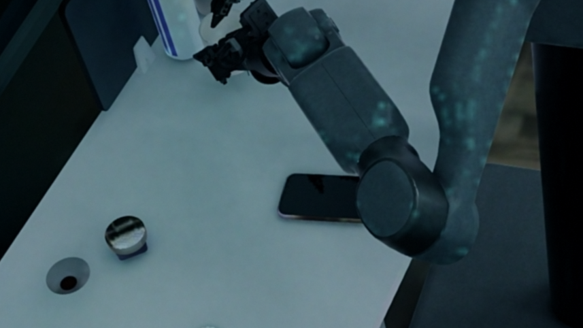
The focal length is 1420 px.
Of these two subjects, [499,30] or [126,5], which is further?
[126,5]

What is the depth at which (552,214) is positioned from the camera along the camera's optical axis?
7.489 feet

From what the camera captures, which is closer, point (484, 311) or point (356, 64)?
point (356, 64)

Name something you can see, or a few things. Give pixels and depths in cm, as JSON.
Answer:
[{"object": "white pump bottle", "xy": [173, 13], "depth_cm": 231.6}, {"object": "small jar", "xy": [123, 233], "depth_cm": 212.9}]

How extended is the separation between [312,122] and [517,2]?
297 millimetres

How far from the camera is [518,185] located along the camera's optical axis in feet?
8.928

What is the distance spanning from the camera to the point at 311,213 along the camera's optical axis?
2.125 metres

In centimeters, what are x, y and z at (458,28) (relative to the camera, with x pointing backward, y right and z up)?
(-158.7, 18.7, 15.1)

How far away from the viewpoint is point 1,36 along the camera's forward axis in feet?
9.647

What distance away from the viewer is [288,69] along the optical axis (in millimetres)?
1809

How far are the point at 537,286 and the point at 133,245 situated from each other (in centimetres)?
82.1

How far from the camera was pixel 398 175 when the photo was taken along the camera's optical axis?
1565mm

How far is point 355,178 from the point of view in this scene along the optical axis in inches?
84.76

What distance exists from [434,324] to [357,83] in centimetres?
93.5

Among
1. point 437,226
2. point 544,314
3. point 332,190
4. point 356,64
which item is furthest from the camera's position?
point 544,314

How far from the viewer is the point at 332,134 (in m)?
1.689

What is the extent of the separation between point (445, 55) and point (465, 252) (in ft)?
0.729

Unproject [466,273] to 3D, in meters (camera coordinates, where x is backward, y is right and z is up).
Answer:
(-2.612, 0.321, -0.200)
